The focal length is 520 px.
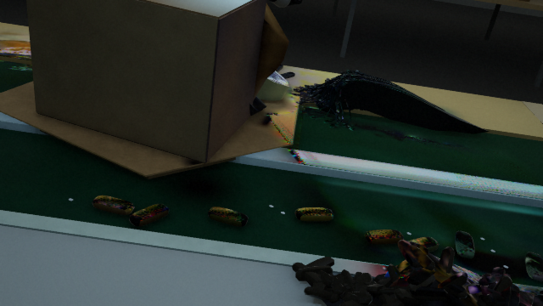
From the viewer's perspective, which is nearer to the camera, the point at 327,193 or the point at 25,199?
the point at 25,199

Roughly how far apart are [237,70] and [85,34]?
395 mm

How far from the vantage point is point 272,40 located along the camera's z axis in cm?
151.1

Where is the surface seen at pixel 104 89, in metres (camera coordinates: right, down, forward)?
(-0.438, -0.166, 1.370)

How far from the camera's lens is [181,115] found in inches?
52.32

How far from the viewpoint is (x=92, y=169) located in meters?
1.332

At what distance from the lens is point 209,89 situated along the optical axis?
1.272m

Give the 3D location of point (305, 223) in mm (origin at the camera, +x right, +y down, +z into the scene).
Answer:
(83, 169, 1260)

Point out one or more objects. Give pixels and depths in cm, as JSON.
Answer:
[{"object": "small elongated block", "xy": [162, 212], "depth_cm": 118.9}]

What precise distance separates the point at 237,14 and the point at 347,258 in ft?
2.111

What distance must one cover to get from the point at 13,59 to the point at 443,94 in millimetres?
1623

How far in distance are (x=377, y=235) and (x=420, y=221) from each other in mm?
176

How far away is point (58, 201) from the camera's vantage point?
3.938 ft

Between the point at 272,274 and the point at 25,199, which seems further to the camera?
the point at 25,199

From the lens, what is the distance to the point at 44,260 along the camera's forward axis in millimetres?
1016

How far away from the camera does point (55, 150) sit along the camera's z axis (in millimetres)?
1388

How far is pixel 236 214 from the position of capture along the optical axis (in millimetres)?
1217

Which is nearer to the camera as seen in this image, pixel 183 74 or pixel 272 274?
pixel 272 274
